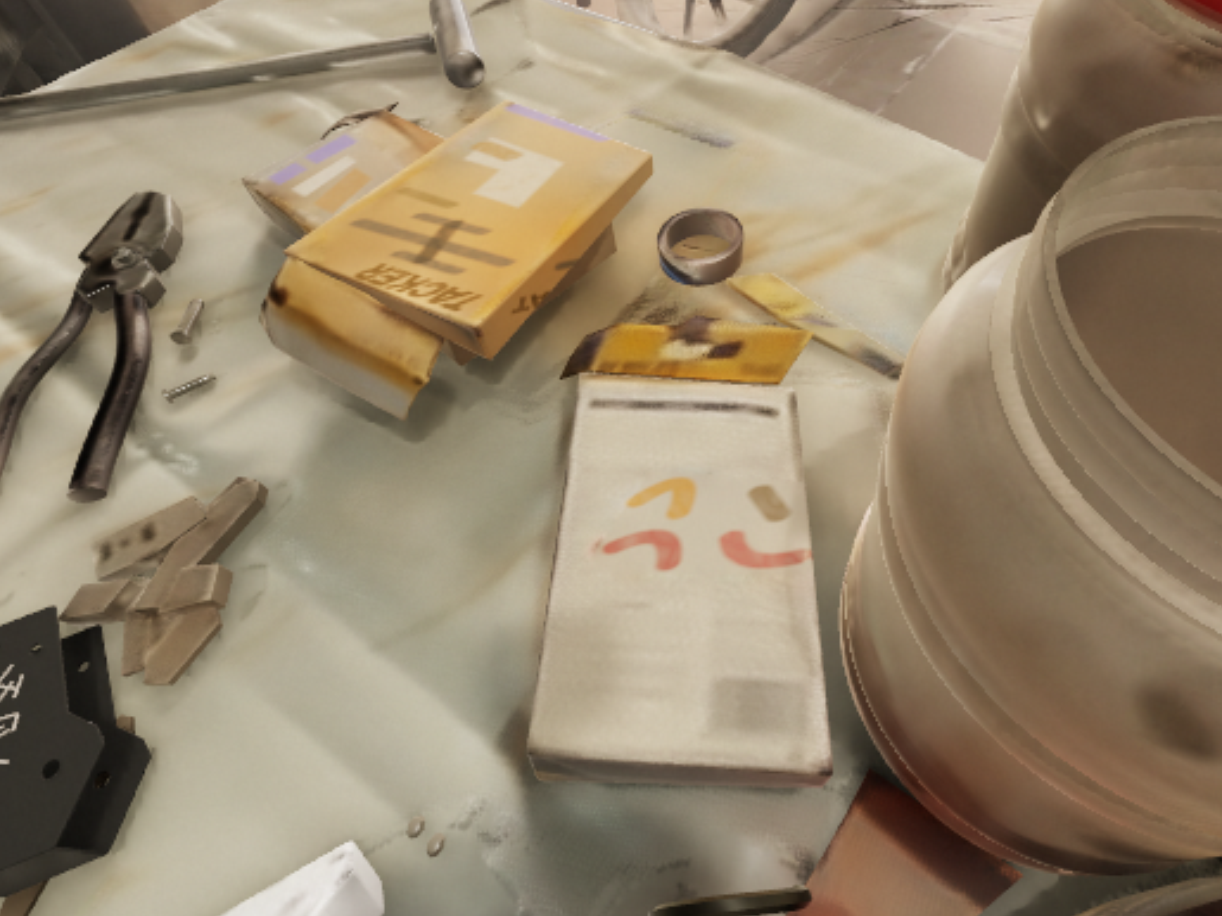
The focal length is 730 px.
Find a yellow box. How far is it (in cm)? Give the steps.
Location: (544, 176)
Opposite edges: (301, 364), (621, 142)
Size in the image = √((621 - 301)² + (364 - 142)²) = 389 px
Physical size ≈ 20.9 cm
Depth = focal length × physical size / size in the image = 730 × 20.9 / 389 = 39.2 cm
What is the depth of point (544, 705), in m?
0.258
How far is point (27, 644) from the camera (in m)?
0.276
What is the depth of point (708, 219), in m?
0.425
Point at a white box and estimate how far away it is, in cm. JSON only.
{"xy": [705, 613], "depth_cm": 27.7}
